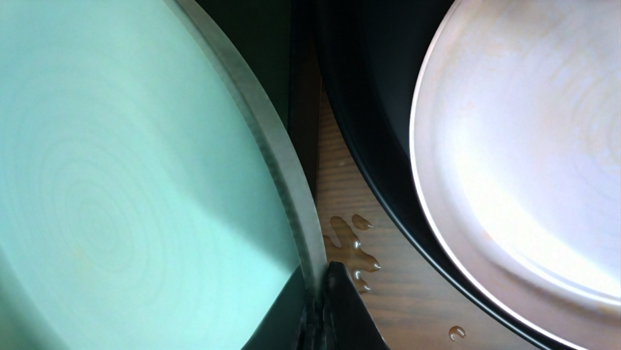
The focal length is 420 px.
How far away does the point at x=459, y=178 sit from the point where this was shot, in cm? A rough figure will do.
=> 20
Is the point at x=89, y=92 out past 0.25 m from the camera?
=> nope
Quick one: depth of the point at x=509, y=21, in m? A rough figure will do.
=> 0.17
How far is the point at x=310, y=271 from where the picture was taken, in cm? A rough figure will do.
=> 8
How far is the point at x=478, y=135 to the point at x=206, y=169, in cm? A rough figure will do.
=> 14
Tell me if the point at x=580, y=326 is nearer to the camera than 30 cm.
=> yep
